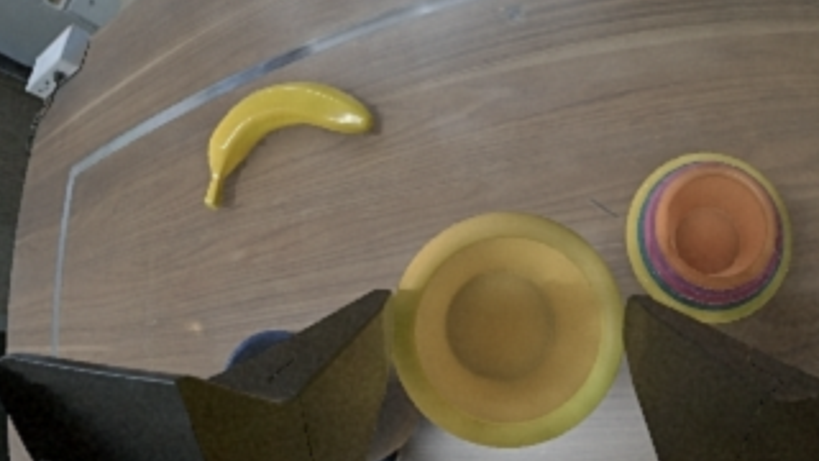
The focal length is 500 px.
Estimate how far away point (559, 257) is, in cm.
11.6
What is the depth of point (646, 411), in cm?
9.5
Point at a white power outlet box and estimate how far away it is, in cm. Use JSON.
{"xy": [72, 42], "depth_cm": 57.2}
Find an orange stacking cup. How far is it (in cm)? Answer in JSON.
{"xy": [720, 203], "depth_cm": 23.1}
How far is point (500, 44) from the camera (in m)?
0.334
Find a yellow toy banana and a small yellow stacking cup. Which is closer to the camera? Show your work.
Yellow toy banana: at (308, 103), depth ≈ 35.0 cm
Small yellow stacking cup: at (533, 341), depth ≈ 14.1 cm
Compare the depths: 14.1 < 35.0
Closer: small yellow stacking cup
